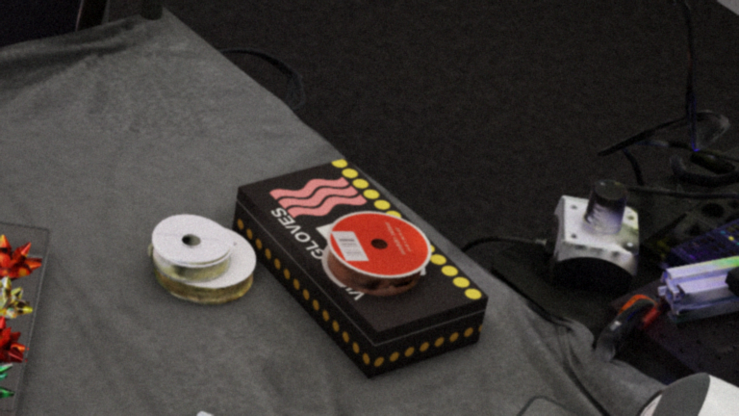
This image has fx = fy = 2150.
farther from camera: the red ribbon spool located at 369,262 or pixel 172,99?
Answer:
pixel 172,99
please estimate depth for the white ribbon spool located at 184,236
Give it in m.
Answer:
2.05 metres
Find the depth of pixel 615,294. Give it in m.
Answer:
2.16 metres
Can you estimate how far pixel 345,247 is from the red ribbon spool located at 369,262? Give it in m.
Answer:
0.03 metres
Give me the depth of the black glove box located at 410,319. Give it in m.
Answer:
1.98 metres
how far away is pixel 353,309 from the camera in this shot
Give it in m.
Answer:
1.98 metres
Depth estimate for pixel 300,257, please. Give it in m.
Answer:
2.04 metres
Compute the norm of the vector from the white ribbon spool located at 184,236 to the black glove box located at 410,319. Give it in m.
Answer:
0.24 metres
